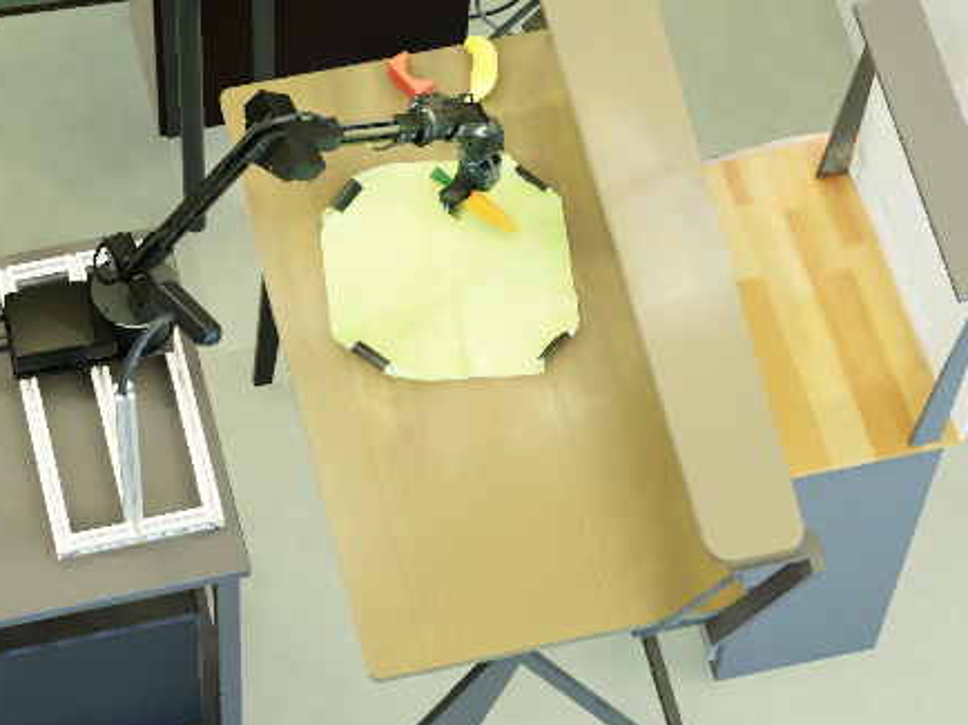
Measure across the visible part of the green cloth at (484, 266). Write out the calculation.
True span ~ 29.2 cm
Endpoints: (326, 279), (570, 260)
Span in pixels = sqrt((570 - 326)**2 + (279 - 260)**2) = 245 px
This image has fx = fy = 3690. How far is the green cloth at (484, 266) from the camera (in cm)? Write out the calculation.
Distance = focal length * true span / span in pixels = 3690 * 29.2 / 245 = 439.8 cm
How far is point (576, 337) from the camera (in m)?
4.349
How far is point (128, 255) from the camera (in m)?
4.216
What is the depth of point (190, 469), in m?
4.268
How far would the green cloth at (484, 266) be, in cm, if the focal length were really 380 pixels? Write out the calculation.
Distance = focal length * true span / span in pixels = 380 * 29.2 / 245 = 45.3 cm
